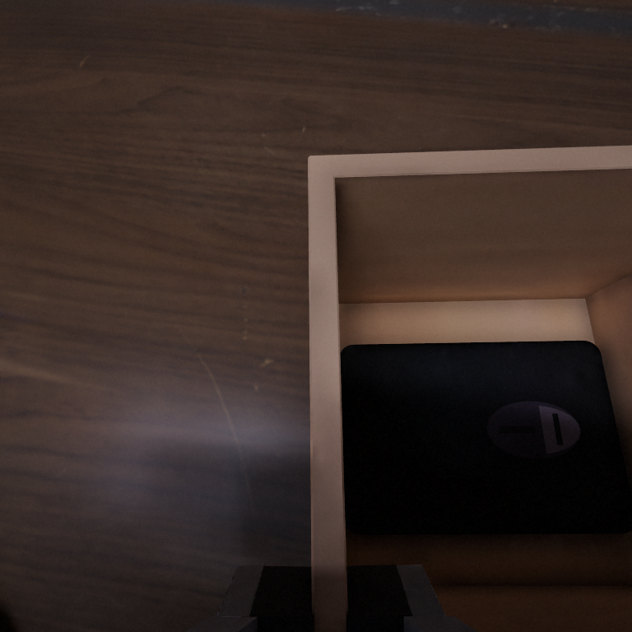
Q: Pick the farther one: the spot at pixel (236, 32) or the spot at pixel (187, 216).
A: The spot at pixel (236, 32), I'd say.
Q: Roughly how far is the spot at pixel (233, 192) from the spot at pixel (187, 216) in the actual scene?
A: That's roughly 2.7cm.
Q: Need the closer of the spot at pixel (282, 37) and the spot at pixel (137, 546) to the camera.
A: Looks like the spot at pixel (137, 546).
